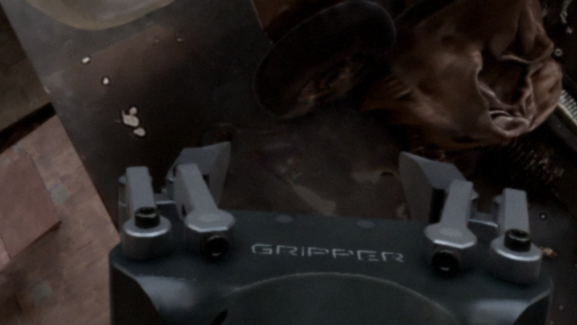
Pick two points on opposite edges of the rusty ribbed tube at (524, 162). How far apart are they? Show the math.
Physical size ~ 2.3 cm
Opposite edges: (515, 174), (533, 151)
Apparent size = sqrt((533 - 515)**2 + (174 - 151)**2) = 29 px
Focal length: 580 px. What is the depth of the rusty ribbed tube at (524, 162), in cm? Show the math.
Distance = focal length * physical size / apparent size = 580 * 2.3 / 29 = 46.0 cm
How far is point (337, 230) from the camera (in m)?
0.138
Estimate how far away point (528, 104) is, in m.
0.391
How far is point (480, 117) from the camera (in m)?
0.371
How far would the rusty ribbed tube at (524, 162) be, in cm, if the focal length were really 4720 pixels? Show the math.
Distance = focal length * physical size / apparent size = 4720 * 2.3 / 29 = 374.3 cm
